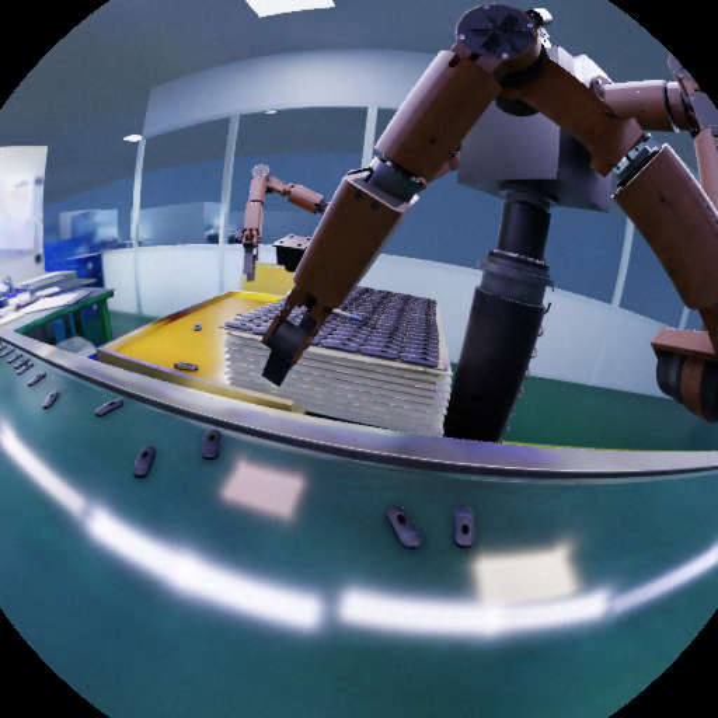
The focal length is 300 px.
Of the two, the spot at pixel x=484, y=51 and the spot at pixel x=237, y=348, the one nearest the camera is the spot at pixel x=484, y=51.
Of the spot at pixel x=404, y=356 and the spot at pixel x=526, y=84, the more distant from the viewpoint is the spot at pixel x=404, y=356.
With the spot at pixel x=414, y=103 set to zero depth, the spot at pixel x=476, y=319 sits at 0.43 metres.
